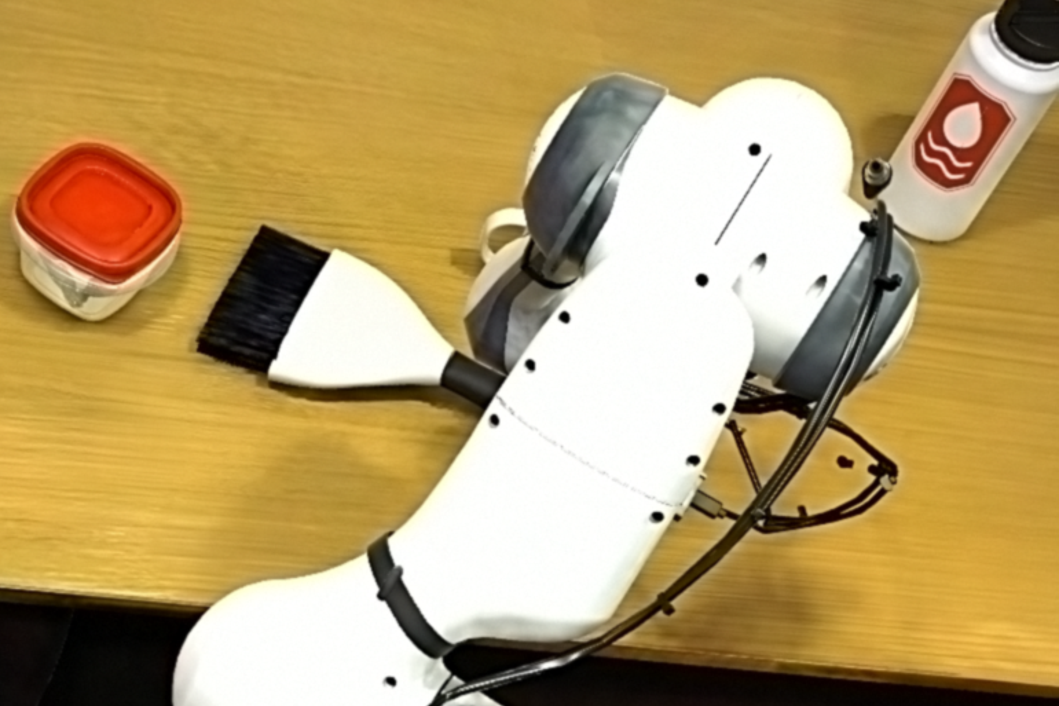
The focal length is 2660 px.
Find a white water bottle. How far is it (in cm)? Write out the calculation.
Pixel: (930, 194)
Edge pixels: (924, 104), (1011, 162)
Apparent size = sqrt((1011 - 924)^2 + (162 - 104)^2) = 105 px
Actual size ≈ 9.0 cm
Distance = focal length * actual size / apparent size = 2660 * 9.0 / 105 = 228.0 cm
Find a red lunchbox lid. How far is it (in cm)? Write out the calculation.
Pixel: (109, 244)
Edge pixels: (37, 169), (162, 252)
Apparent size = sqrt((162 - 37)^2 + (252 - 169)^2) = 150 px
Actual size ≈ 11.5 cm
Distance = focal length * actual size / apparent size = 2660 * 11.5 / 150 = 203.9 cm
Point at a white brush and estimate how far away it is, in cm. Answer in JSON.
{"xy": [330, 337], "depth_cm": 207.9}
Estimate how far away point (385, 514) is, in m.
2.038
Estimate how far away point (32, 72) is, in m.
2.200
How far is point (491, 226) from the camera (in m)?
2.146
